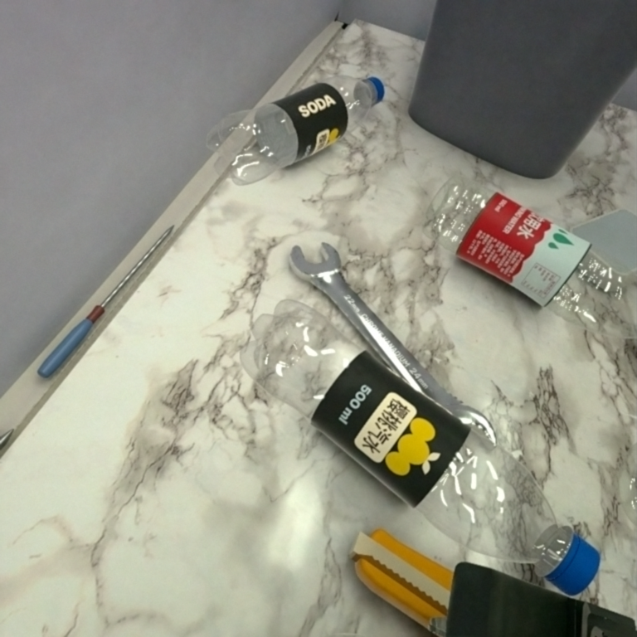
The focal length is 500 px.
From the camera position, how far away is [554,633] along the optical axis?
0.527 feet

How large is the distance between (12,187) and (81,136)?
0.060m

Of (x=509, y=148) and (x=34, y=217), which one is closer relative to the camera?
(x=34, y=217)

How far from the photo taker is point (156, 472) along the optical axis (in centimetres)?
29.5

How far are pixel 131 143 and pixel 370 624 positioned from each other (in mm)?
348

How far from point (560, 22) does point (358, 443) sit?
1.404 feet

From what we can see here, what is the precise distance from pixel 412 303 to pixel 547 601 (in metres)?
0.277

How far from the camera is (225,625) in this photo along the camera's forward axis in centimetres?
25.4

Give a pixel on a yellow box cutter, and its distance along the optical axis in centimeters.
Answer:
(401,580), 26.5 centimeters

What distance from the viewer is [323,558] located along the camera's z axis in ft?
0.924

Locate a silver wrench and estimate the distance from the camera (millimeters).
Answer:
(333, 281), 407 millimeters

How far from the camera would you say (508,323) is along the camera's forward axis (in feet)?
1.388

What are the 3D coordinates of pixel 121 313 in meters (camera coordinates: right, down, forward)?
(-0.143, -0.004, 0.361)

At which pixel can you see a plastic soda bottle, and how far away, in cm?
[260, 139], 43.3 cm

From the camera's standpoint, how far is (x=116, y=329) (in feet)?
1.153

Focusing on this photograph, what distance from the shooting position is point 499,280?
455 millimetres

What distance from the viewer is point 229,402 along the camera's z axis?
0.332 m

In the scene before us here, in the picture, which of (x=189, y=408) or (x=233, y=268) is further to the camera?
(x=233, y=268)

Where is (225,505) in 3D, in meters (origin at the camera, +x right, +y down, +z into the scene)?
(-0.055, 0.109, 0.290)

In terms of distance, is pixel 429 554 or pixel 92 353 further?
pixel 92 353
